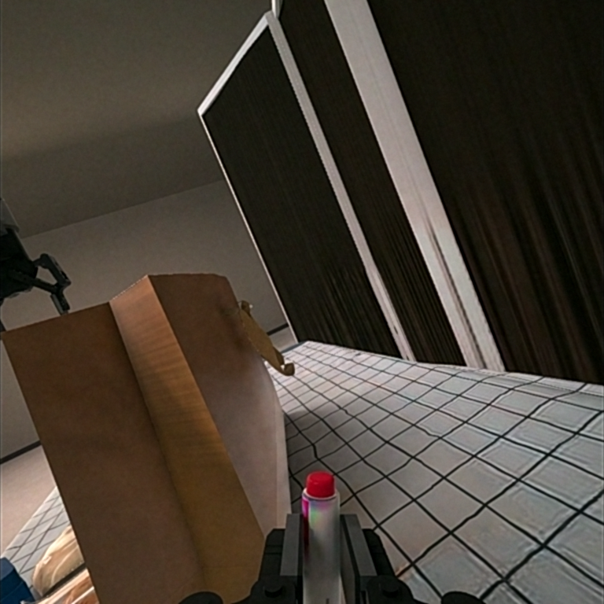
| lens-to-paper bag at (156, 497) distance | 23.0 cm. |
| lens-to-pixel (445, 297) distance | 75.9 cm. |
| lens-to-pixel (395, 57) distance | 68.0 cm. |
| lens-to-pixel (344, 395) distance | 58.2 cm. |
